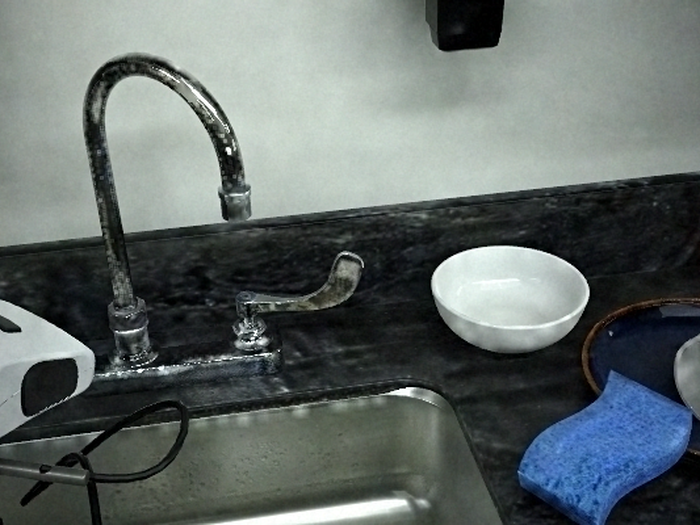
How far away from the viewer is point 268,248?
0.82m

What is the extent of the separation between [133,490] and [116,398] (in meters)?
0.09

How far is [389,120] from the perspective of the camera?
79.8 cm

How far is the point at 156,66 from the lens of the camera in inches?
23.42

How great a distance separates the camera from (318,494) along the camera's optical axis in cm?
81.5

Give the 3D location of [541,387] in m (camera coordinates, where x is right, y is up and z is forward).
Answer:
(0.161, -0.106, 0.758)

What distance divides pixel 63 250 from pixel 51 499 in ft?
0.71

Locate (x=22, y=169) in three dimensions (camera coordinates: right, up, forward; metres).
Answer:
(-0.279, 0.079, 0.758)

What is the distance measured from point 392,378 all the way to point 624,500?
216 mm

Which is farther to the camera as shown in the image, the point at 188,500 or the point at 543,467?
the point at 188,500

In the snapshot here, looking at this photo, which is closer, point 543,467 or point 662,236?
point 543,467

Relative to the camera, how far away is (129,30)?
71.7 cm

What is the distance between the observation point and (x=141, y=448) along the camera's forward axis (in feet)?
2.48

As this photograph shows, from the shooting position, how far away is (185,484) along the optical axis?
0.79m

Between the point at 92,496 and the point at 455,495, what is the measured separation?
44.7 centimetres

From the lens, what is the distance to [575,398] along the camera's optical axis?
74.5 centimetres

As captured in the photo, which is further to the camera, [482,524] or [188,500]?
[188,500]
